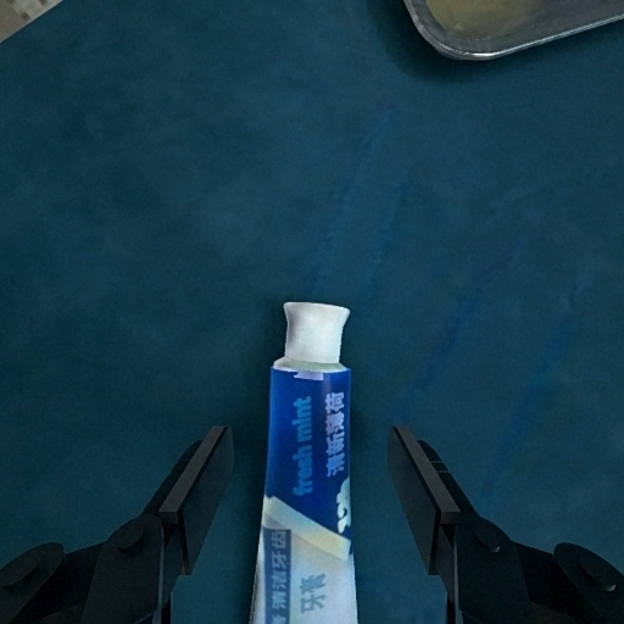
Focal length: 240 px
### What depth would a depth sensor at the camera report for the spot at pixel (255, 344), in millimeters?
About 128 millimeters.

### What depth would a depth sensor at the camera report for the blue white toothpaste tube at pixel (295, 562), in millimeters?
About 92 millimeters.

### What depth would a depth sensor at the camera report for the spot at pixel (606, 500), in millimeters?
About 119 millimeters.

